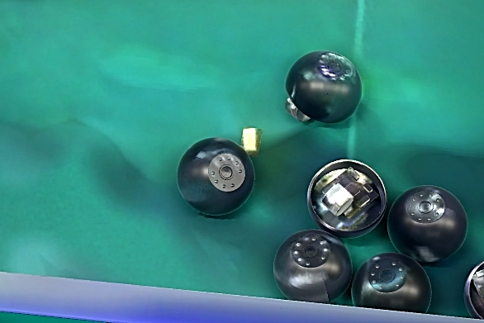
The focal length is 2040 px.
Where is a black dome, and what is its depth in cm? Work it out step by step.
Pixel: (217, 164)
Edge pixels: (176, 176), (255, 176)
Size in pixels = 255 - 176 = 79 px
Real size ≈ 7.4 cm
Depth = focal length · real size / size in pixels = 2040 · 7.4 / 79 = 191.1 cm
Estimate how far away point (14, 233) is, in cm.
193.8
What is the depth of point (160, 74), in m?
2.000
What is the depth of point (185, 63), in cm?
200.4
